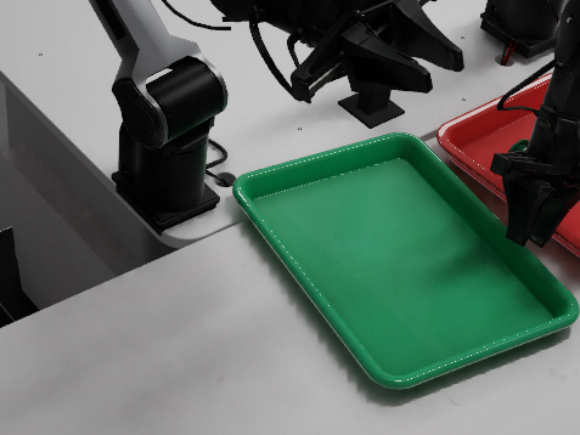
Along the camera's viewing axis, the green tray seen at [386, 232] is 1.3 m out.
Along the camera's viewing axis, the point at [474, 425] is 1.1 m out.
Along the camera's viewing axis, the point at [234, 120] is 1.4 m out.
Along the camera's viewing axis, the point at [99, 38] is 1.5 m out.
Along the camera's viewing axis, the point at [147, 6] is 1.2 m out.
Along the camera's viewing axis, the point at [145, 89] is 1.1 m out.
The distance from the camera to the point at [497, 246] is 1.3 m.
